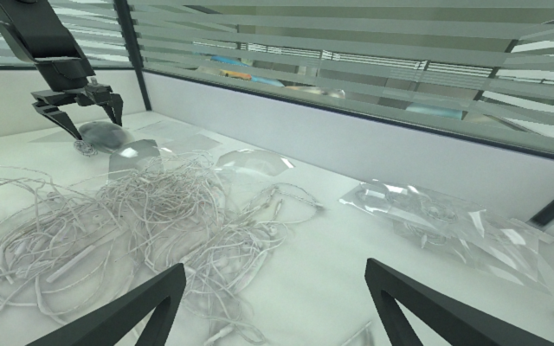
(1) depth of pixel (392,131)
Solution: 330 mm
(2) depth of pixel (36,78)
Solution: 419 mm
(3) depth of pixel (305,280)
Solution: 207 mm
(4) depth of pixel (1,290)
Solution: 171 mm
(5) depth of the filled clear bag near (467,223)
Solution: 236 mm
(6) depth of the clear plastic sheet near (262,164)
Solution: 378 mm
